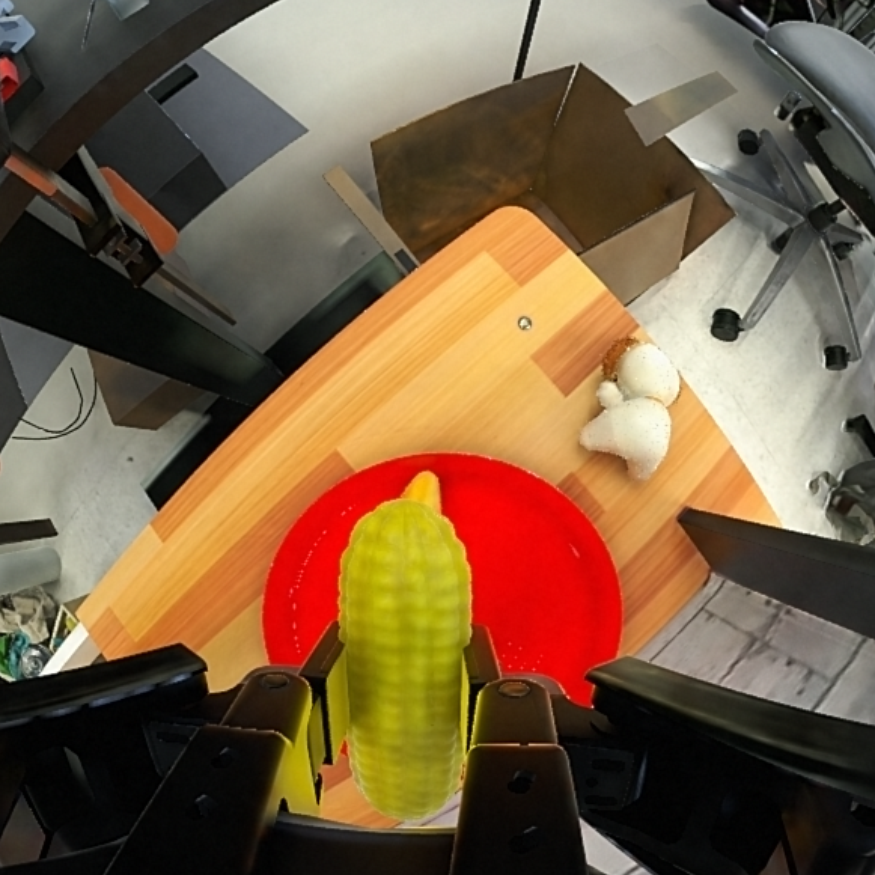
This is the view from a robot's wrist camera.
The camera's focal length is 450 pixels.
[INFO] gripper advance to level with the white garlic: 76 millimeters
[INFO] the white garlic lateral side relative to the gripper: right
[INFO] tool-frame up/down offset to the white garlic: 66 millimeters up
